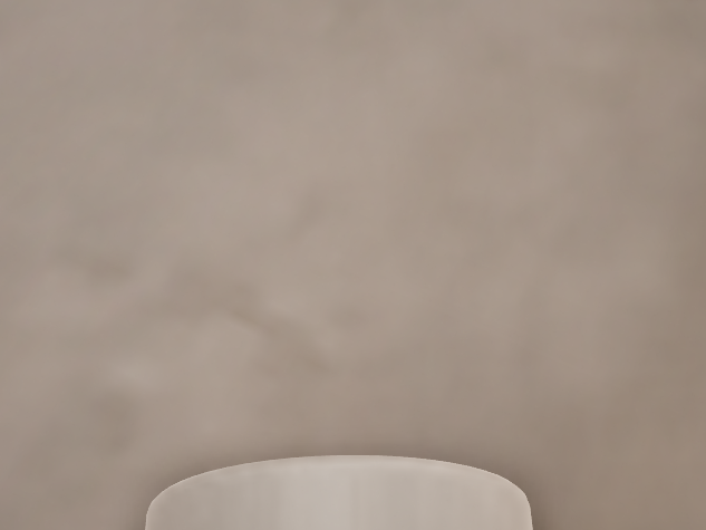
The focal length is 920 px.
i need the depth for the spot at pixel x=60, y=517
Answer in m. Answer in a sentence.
The spot at pixel x=60, y=517 has a depth from the camera of 0.123 metres.
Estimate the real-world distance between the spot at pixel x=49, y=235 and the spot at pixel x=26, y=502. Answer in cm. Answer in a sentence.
The spot at pixel x=49, y=235 and the spot at pixel x=26, y=502 are 4.1 centimetres apart.
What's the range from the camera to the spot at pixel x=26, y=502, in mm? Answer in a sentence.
The estimated depth of the spot at pixel x=26, y=502 from the camera is 123 millimetres.
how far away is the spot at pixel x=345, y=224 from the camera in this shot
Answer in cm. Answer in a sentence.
The spot at pixel x=345, y=224 sits 14.5 centimetres from the camera.
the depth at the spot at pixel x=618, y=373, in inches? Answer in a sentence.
Along the camera's viewing axis, the spot at pixel x=618, y=373 is 5.3 inches out.
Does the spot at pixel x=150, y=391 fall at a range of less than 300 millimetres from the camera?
yep
